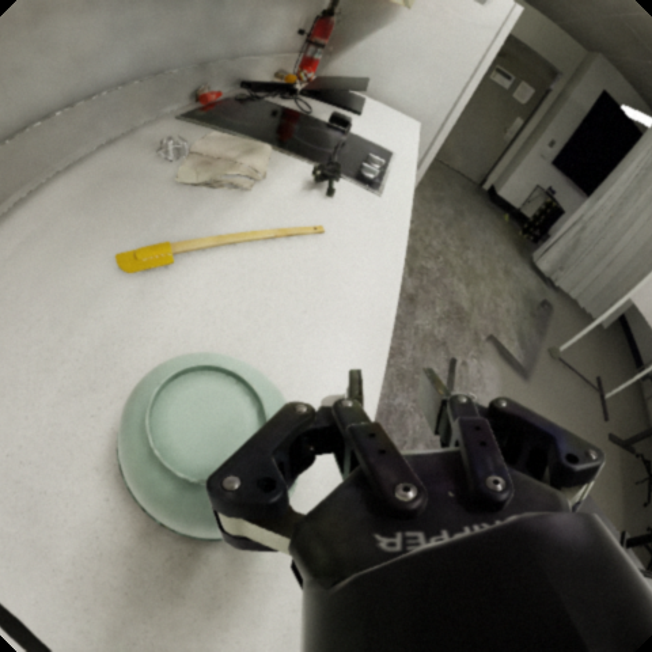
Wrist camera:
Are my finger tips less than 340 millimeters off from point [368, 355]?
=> Yep
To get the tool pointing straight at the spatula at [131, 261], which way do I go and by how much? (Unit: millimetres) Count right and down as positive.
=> -262, -67
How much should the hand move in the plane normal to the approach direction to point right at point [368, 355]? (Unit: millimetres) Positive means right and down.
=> 10, 50
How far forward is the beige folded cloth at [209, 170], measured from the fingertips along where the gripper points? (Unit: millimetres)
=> 313
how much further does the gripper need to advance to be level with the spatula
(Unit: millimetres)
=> 149
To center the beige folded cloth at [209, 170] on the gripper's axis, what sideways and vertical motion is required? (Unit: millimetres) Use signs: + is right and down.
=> -226, -201
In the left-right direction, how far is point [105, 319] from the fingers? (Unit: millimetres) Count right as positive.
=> -263
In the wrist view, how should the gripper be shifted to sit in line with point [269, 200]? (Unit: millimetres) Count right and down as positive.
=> -130, -145
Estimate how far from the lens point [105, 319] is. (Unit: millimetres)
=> 262
